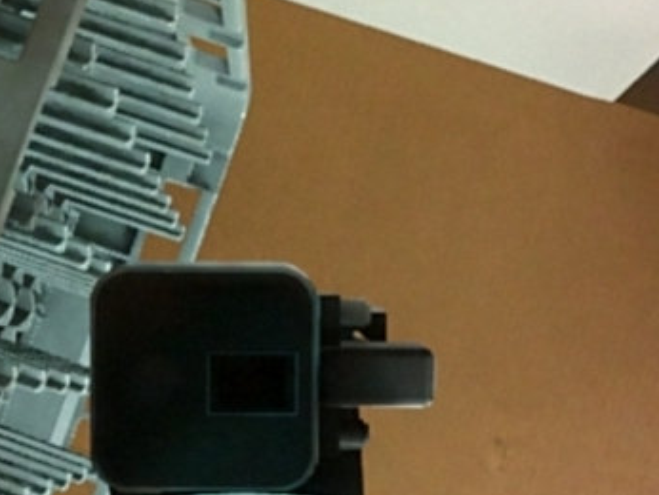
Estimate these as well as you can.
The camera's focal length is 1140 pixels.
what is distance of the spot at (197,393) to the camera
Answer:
Depth: 20.6 centimeters.
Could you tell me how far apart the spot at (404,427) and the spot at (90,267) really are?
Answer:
Around 41.4 centimeters, point to point.
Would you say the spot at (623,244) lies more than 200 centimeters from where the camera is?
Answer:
No.
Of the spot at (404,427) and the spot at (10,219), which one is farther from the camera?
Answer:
The spot at (404,427).
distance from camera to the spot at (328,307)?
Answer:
The depth is 21.7 centimeters.
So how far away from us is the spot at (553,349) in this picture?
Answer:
Approximately 88.5 centimeters.
